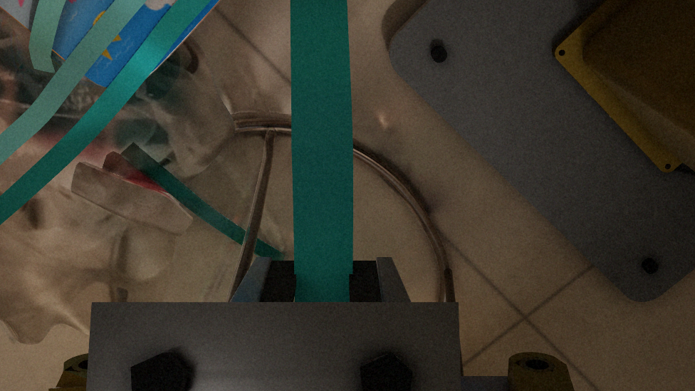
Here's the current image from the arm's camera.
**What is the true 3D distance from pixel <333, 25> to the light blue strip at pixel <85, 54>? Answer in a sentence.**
It comes to 351 mm.

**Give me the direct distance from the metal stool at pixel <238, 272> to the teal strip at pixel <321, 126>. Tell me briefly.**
Roughly 385 mm.

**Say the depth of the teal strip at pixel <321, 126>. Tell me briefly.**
190 mm, roughly.

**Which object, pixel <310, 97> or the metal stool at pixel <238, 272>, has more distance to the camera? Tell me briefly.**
The metal stool at pixel <238, 272>, I'd say.

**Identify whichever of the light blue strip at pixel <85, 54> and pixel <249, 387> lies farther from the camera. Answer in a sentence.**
I think the light blue strip at pixel <85, 54>.

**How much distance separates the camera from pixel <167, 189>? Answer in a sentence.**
I'd estimate 755 mm.

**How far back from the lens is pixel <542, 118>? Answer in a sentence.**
The camera is 809 mm from pixel <542, 118>.

